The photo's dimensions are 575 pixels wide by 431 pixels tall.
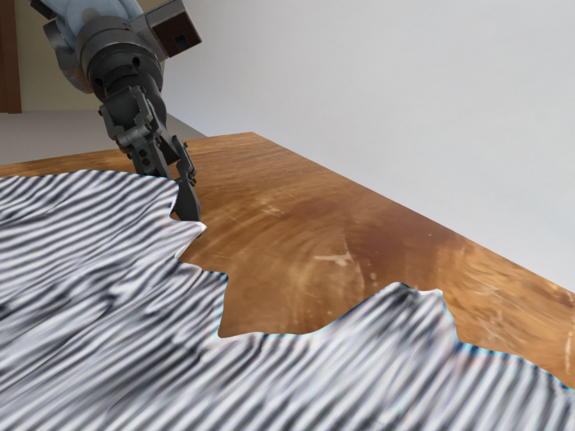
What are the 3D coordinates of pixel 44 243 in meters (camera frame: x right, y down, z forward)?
(-0.153, 0.018, 0.241)

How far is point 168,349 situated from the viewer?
0.184 metres

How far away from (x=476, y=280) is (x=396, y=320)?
0.288 metres

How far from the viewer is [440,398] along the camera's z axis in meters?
0.161

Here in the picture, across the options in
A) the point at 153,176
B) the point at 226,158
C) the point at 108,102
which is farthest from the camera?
the point at 226,158

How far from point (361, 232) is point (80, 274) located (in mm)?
329

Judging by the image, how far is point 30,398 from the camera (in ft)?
0.515

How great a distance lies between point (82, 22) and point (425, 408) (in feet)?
1.510

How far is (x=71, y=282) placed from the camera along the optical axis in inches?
8.45

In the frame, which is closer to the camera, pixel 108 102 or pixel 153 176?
pixel 153 176

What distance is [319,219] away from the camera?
471mm

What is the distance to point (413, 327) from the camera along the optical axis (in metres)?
0.203

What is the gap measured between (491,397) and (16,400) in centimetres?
19.7

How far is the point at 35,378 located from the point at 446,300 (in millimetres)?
354

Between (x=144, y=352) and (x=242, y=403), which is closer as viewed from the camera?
(x=242, y=403)

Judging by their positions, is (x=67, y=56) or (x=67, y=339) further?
(x=67, y=56)

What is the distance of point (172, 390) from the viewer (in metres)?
0.162

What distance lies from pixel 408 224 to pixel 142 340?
0.415 meters

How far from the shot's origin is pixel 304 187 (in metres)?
0.542

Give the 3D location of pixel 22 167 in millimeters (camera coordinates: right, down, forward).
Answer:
(-277, -50, 402)

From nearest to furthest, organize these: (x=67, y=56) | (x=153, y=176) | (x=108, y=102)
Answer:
(x=153, y=176)
(x=108, y=102)
(x=67, y=56)

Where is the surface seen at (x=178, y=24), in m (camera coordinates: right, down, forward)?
(-0.113, -0.198, 0.398)

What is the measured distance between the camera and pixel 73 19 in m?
0.400
